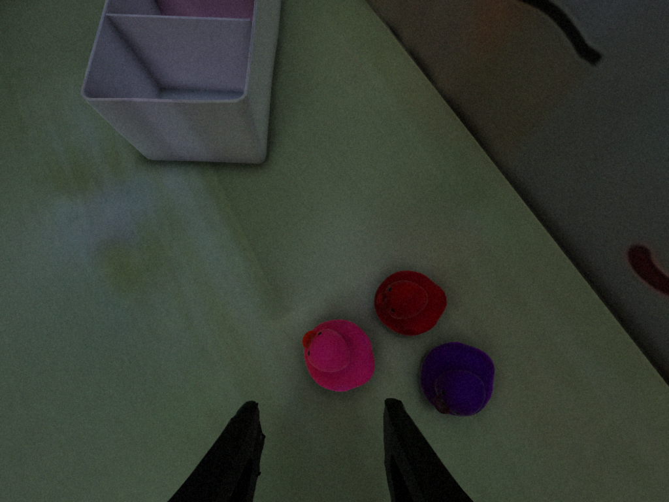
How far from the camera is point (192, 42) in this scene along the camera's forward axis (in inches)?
8.80

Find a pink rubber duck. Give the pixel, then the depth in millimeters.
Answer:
(330, 342), 175 millimeters

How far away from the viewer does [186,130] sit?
0.213 metres

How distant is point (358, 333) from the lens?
0.205 metres

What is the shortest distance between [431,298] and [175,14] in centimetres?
35.1

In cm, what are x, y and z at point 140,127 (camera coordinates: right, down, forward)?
(-14.6, -9.3, 21.2)

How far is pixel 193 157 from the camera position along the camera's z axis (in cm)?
25.0

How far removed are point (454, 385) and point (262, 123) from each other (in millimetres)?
242

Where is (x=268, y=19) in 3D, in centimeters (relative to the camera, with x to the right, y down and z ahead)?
(-5.8, -20.1, 24.5)

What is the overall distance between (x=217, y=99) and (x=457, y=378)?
0.310 meters

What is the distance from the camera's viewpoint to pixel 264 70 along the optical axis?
0.779 ft

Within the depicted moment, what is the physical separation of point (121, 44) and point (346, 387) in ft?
1.024

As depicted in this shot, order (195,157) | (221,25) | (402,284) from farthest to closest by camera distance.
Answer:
(195,157) > (221,25) > (402,284)

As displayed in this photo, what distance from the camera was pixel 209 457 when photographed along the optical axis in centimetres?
6.6

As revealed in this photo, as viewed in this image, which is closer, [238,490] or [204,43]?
[238,490]

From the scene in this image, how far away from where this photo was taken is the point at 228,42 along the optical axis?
8.79 inches

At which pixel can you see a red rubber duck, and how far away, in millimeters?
(414, 304), 181 millimeters

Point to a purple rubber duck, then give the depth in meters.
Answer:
(467, 383), 0.172 meters

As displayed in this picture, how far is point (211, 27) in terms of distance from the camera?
0.212 metres

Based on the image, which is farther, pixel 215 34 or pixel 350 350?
pixel 215 34
